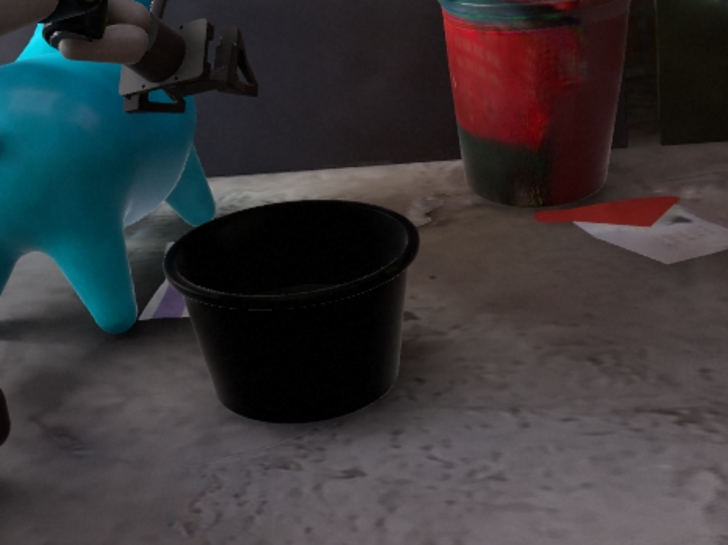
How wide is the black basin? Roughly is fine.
Approximately 0.2 m.
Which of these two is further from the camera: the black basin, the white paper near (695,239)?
The white paper.
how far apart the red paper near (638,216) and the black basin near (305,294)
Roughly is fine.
Approximately 0.6 m.
